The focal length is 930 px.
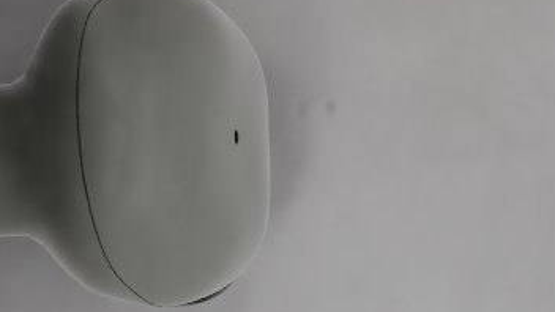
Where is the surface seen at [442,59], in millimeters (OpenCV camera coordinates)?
(50, -29, 285)

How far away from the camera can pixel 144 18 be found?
0.160 m

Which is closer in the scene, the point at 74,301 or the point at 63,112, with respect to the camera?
the point at 63,112

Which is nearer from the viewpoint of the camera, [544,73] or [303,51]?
[303,51]

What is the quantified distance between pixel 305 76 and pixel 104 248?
128 millimetres

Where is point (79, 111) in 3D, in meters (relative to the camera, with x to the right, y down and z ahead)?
(-0.032, -0.007, 0.148)

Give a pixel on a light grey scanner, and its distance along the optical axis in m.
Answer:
(103, 133), 0.147 m

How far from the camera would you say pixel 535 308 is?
0.295m

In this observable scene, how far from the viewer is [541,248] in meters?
0.296

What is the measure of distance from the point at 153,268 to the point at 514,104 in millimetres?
167

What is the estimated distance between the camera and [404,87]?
0.281 meters

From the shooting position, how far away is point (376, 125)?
277mm

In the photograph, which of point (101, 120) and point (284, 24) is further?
point (284, 24)

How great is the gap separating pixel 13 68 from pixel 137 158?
0.356ft

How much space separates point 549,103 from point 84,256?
187 mm

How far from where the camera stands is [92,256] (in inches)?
6.12

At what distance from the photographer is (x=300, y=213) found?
26.9cm

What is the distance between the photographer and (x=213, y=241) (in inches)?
6.73
